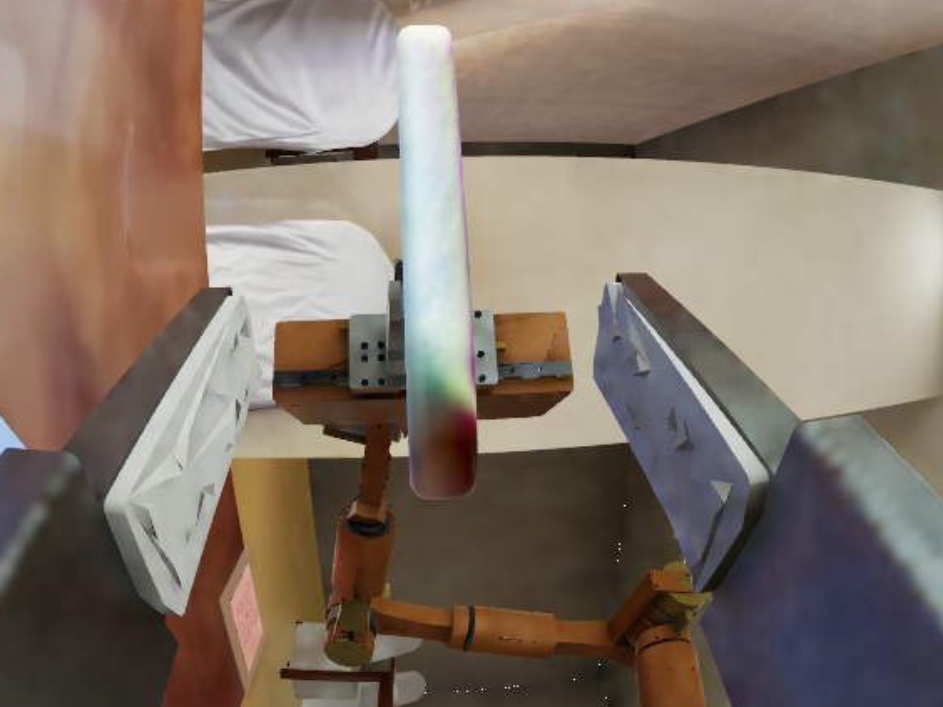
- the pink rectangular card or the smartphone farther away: The pink rectangular card.
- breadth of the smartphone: 0.4 in.
